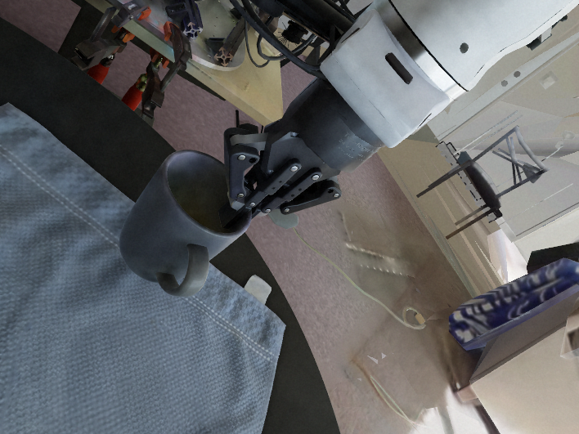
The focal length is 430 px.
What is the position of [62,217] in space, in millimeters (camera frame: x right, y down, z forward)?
(-223, 0, 423)

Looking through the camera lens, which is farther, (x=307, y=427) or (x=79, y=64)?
(x=79, y=64)

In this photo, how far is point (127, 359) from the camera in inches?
15.41

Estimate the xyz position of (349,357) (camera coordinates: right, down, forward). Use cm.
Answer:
(25.5, 59.8, 184.0)

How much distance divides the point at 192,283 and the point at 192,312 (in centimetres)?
14.4

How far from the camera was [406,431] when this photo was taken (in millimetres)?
1824

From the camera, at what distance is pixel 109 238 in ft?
1.467

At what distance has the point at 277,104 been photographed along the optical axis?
0.866 m

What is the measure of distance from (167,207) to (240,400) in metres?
0.230

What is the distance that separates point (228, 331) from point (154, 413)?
0.126m

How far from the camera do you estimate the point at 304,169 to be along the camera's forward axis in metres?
0.359

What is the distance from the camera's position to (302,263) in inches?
78.16

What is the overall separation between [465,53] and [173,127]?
176.2 centimetres

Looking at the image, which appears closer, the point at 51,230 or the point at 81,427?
the point at 81,427

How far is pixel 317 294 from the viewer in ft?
6.336

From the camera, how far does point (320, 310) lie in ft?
6.172

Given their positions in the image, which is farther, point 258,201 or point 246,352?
point 246,352
